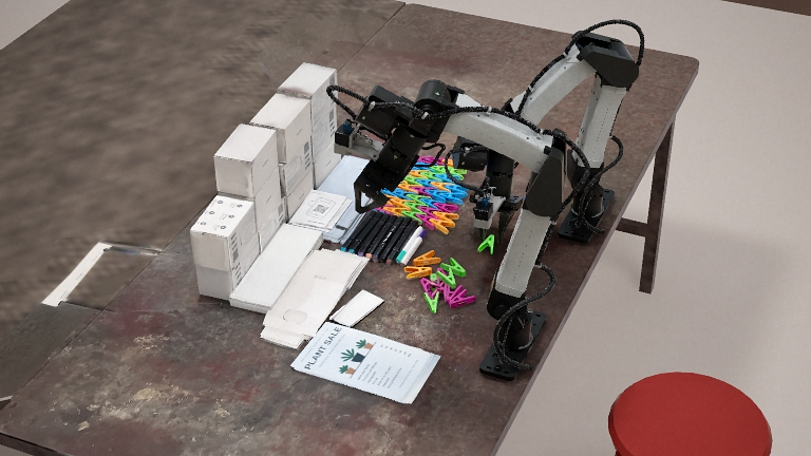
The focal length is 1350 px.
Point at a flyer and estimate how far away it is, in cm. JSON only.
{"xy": [400, 362], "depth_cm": 254.0}
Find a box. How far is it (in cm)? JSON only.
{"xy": [290, 204], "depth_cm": 287.5}
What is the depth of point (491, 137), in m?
2.289
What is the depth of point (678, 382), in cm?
291.7
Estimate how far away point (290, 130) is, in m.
2.770
